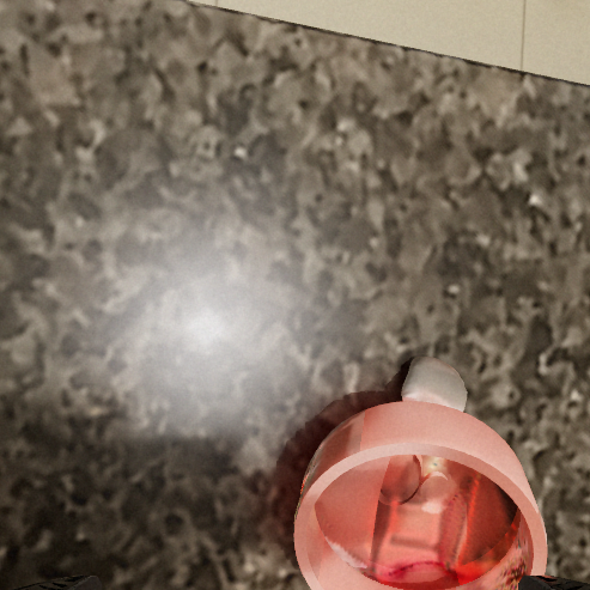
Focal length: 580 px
In this photo, does the spot at (569, 105) lie less than 0.11 m from the point the shot was taken from? True or false? Answer: False
Which one is deeper in the image, the spot at (64, 414) or the spot at (524, 132)? Answer: spot at (524, 132)
Along the viewing direction, how far away is the spot at (52, 584) (m)? Just the number. Answer: 0.120
What depth would a depth sensor at the camera report for the spot at (535, 281) (m)? Just the number. Answer: 0.263
Estimate the true distance between the spot at (52, 584) and the spot at (64, 414). (in m) Just the number. Answer: 0.104
I'd like the distance from the camera to the spot at (340, 52). (in m) Just the number. Answer: 0.247
Guess how far the spot at (186, 287) is from the lens. (in m) Just the number. Answer: 0.228
